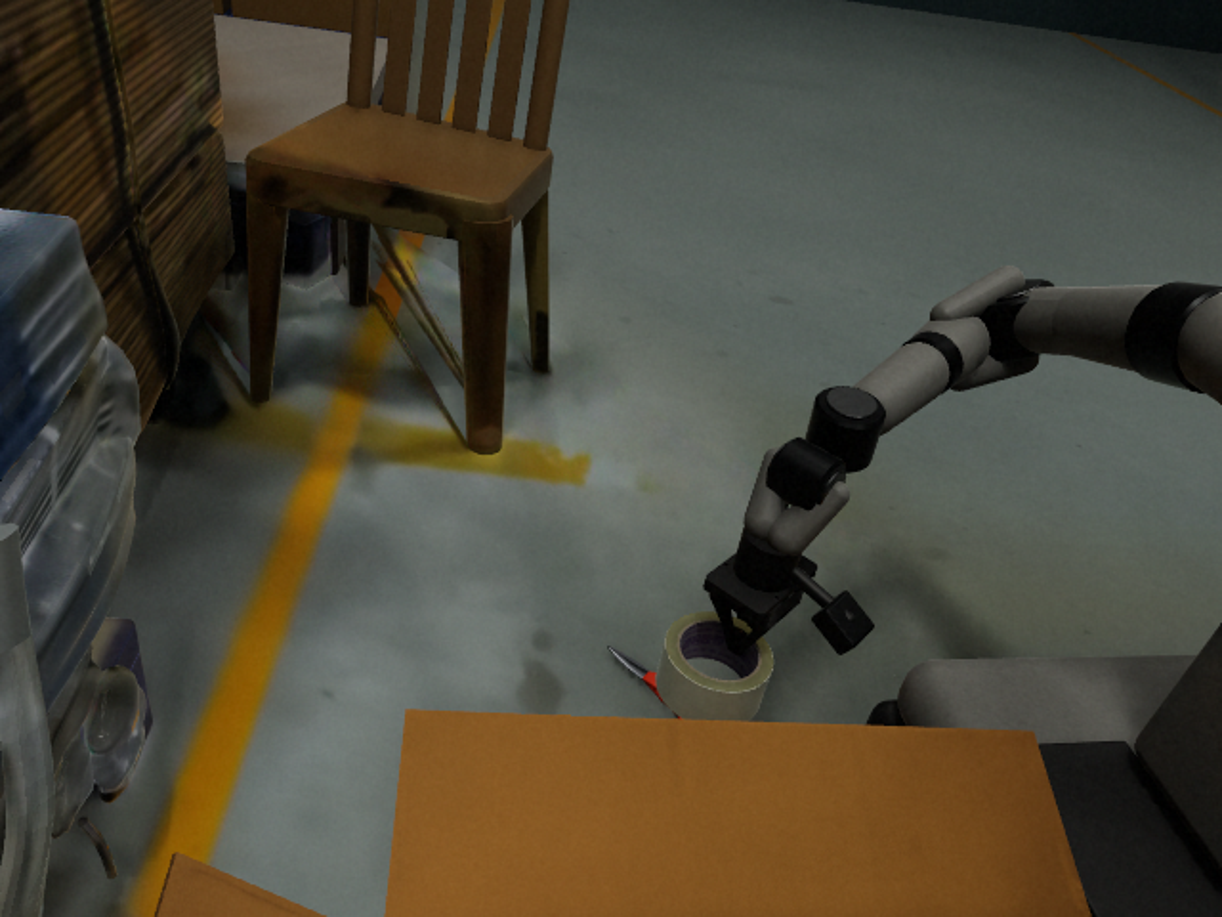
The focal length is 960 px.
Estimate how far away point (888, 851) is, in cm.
74.3
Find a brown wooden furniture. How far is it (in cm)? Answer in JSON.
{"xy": [485, 191], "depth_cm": 136.9}
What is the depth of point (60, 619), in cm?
69.7
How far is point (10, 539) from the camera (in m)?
0.59
